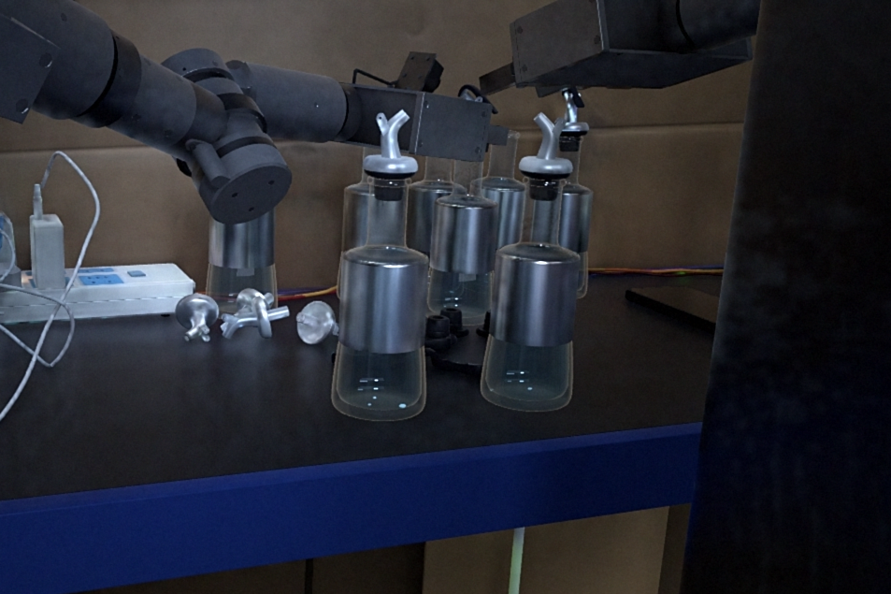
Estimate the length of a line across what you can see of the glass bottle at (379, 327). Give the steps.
Actual span ≈ 15.3 cm
Edges: (378, 420), (383, 179)
Span in the image = √((383 - 378)² + (420 - 179)²) = 241 px
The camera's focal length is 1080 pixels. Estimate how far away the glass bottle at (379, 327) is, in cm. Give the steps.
Distance = focal length · actual span / span in the image = 1080 · 15.3 / 241 = 68.6 cm
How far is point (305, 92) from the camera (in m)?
0.740
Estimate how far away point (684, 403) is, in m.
0.758
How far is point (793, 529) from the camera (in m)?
0.368
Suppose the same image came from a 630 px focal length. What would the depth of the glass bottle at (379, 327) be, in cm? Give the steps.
Distance = focal length · actual span / span in the image = 630 · 15.3 / 241 = 40.0 cm
